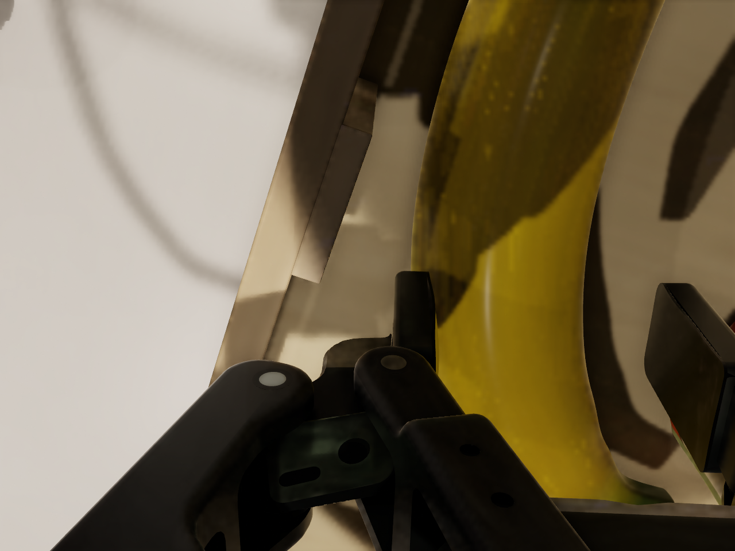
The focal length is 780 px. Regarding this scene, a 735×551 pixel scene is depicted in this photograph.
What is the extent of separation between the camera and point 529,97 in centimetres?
14.4

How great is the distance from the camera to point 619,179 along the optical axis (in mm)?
186

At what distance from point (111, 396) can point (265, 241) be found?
0.103m

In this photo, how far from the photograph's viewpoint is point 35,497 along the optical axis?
238 mm

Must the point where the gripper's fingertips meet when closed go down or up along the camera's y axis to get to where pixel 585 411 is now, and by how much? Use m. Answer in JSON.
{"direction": "down", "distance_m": 0.023}

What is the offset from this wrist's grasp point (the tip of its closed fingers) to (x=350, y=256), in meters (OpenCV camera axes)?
(-0.040, -0.013, 0.028)

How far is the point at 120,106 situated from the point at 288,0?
4.8 cm

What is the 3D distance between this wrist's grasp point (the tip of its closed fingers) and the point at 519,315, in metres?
0.009

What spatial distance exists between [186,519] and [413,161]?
0.117m

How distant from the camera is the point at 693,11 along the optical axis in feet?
0.559

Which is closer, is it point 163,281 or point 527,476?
point 527,476

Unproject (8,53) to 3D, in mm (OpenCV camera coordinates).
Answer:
(-84, -52, 184)

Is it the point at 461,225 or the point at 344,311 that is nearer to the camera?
the point at 461,225

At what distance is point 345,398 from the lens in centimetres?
12.2

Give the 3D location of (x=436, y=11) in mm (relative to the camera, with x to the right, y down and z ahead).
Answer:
(15, -58, 172)

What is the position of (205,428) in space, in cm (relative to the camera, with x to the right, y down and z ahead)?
(-2.1, 2.0, 10.4)

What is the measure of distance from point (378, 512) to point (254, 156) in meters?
0.100

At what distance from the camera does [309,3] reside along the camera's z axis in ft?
0.582

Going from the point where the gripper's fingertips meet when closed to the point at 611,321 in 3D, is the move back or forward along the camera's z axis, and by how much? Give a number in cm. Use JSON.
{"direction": "forward", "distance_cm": 3.3}

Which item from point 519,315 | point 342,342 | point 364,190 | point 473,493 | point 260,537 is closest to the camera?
point 473,493

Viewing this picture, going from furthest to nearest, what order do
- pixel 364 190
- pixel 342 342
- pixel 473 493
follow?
pixel 364 190
pixel 342 342
pixel 473 493

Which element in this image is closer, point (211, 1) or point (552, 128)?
point (552, 128)

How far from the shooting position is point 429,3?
0.172 metres

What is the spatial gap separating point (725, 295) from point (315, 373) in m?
0.107

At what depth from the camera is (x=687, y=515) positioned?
0.095 metres

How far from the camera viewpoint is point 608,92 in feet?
0.476

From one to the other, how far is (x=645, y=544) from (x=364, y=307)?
0.394ft
